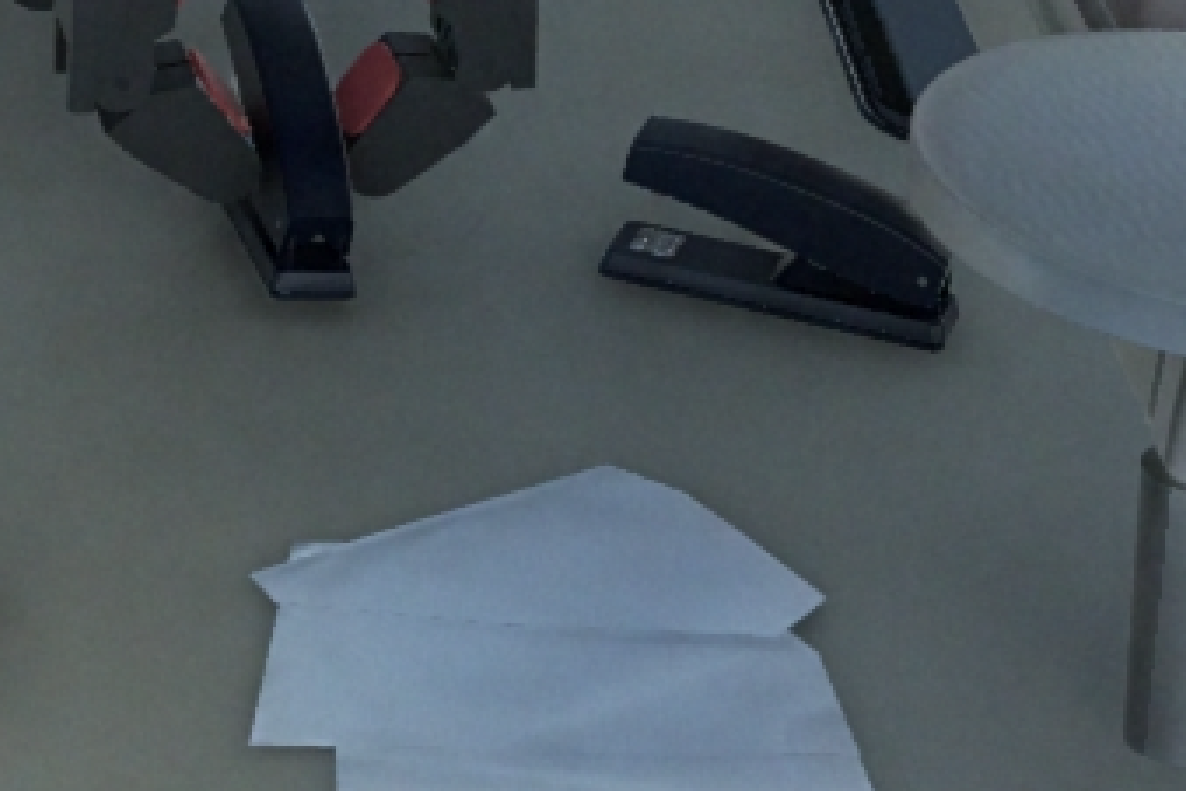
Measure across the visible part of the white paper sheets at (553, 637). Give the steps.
True size ~ 15.2 cm
Endpoints: (273, 637), (793, 637)
Apparent size = 793 - 273 = 520 px
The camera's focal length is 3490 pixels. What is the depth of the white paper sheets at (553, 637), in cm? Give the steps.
Depth = focal length * true size / apparent size = 3490 * 15.2 / 520 = 102.0 cm
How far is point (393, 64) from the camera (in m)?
1.217
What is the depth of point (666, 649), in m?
1.017
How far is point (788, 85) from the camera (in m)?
1.387
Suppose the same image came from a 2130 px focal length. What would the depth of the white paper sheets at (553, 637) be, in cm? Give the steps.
Depth = focal length * true size / apparent size = 2130 * 15.2 / 520 = 62.3 cm
